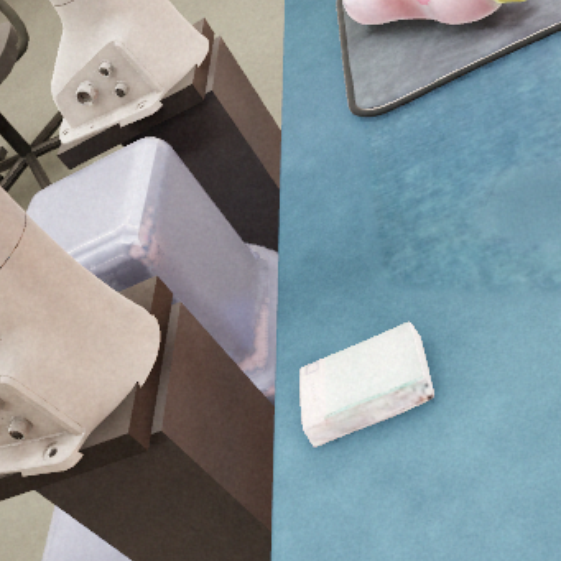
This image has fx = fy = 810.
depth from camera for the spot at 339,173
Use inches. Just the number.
27.9

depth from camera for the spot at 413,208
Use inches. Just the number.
24.6

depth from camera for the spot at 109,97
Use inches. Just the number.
39.0

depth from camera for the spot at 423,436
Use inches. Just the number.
18.6

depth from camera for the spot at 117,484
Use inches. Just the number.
25.6

